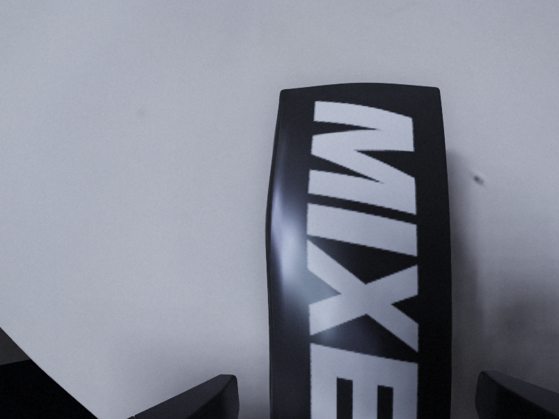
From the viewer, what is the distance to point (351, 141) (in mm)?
97

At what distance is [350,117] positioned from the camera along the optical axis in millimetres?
98

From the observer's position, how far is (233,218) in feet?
0.453

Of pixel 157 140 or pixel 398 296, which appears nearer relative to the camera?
pixel 398 296

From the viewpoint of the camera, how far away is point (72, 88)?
155 mm

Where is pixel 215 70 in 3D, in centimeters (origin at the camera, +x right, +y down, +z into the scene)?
(-2.3, -4.9, 14.8)

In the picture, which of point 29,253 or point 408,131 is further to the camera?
point 29,253

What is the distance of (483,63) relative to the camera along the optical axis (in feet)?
0.456

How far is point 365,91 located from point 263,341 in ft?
0.262

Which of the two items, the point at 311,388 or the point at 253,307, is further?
the point at 253,307

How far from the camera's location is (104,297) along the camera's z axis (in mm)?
140

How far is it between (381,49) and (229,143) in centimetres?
6.2

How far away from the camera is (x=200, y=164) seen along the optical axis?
0.467ft

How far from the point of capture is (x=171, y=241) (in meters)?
0.140

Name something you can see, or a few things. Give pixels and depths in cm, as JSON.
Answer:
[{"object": "black box", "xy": [325, 225], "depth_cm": 9.4}]

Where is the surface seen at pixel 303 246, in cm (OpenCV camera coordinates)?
(0.5, 0.8, 9.5)

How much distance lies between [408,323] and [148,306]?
3.41 inches

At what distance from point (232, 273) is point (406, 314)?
0.063 m
